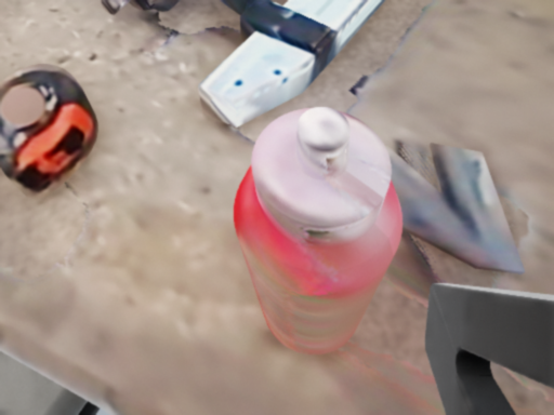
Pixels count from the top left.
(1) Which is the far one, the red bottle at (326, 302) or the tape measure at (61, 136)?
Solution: the tape measure
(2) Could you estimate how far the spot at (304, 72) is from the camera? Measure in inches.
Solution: about 13.3 in
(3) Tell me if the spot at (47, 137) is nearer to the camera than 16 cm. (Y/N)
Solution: N
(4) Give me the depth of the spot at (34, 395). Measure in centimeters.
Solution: about 86.1 cm
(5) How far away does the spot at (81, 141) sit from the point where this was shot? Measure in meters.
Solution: about 0.310 m
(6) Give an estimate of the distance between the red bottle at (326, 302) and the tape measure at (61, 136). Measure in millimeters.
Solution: about 227 mm
